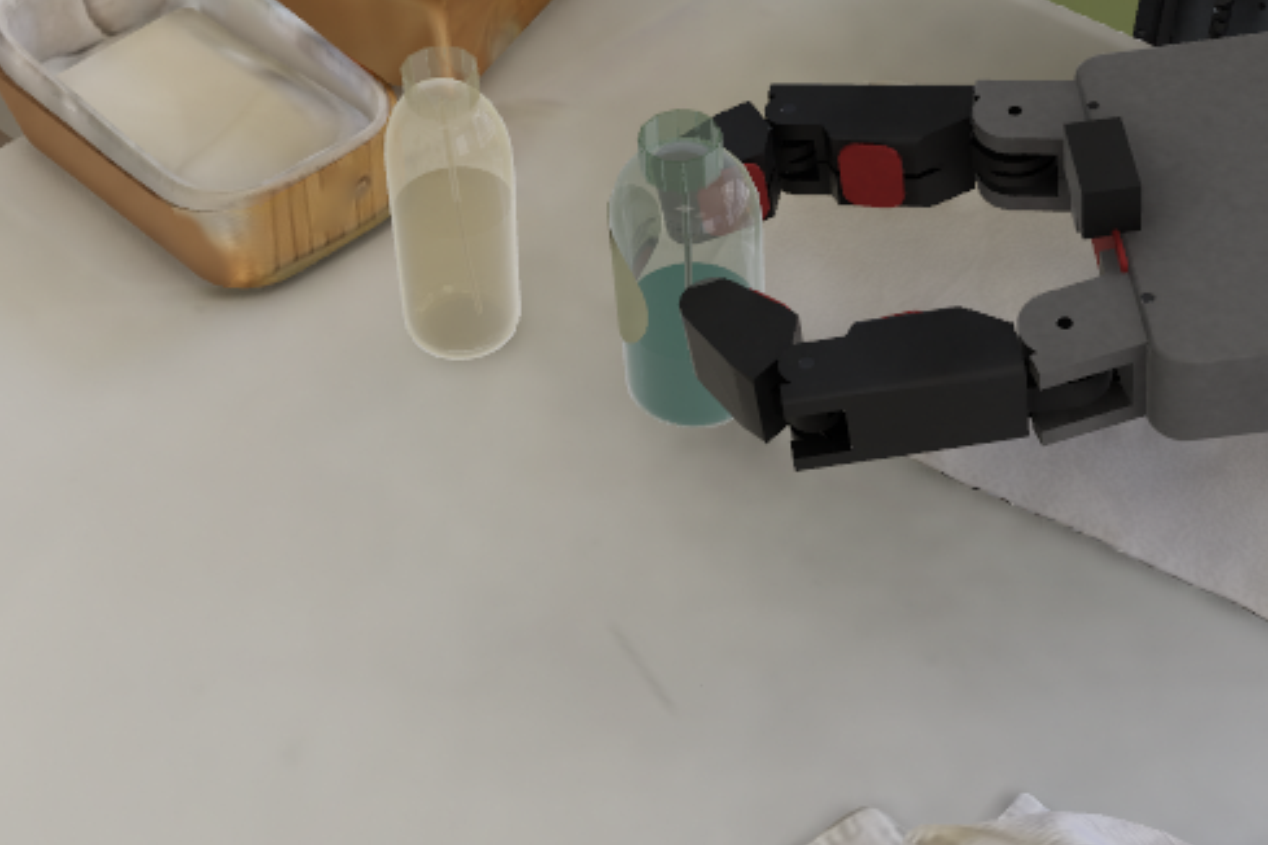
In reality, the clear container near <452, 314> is 5.4 cm wide.
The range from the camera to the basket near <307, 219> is 86.4 cm.
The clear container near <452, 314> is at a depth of 81.2 cm.
